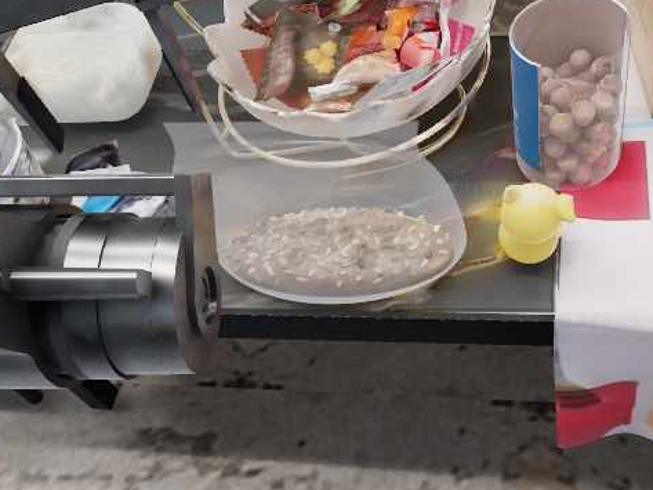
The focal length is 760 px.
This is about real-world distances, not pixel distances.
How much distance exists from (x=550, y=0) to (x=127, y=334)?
0.509 metres

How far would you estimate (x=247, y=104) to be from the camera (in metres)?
0.693

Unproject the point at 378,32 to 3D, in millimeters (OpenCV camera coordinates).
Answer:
(52, -208, 752)

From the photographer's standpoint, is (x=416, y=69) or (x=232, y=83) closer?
(x=416, y=69)

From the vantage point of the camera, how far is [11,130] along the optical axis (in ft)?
2.842

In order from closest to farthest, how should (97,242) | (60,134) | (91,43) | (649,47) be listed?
(97,242) < (60,134) < (649,47) < (91,43)

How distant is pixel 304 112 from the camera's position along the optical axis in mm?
663

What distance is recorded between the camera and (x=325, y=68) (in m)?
0.740

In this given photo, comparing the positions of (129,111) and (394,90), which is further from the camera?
(129,111)

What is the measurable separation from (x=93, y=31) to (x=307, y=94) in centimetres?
28.3

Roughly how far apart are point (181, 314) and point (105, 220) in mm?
50

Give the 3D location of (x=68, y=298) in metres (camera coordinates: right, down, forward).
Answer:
(-0.094, 0.020, 0.290)

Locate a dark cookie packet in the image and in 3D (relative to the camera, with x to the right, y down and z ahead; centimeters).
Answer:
[315, 64], at (-0.9, -17.2, 74.0)

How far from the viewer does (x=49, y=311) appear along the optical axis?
0.969 ft

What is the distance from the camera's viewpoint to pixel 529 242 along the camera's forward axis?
0.611 m

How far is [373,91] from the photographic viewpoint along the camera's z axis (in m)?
0.652

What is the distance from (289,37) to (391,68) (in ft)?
0.394

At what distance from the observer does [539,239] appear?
0.606m
